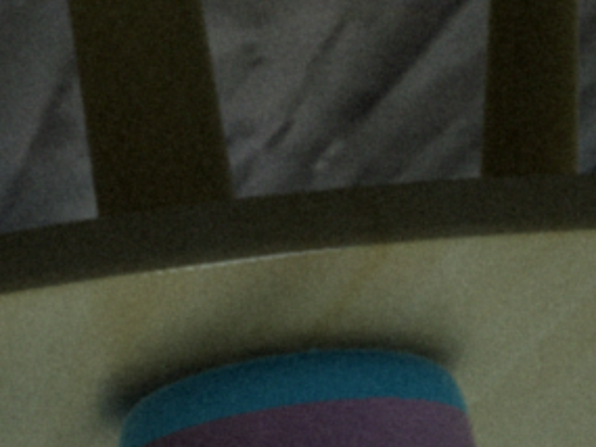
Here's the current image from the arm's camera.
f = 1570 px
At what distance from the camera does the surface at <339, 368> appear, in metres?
around 0.326 metres
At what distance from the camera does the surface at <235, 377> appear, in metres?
around 0.326 metres
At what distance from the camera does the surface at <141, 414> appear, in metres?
around 0.338 metres
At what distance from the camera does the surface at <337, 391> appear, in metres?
around 0.323 metres
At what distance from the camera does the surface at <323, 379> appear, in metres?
around 0.324 metres
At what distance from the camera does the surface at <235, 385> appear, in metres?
around 0.325 metres
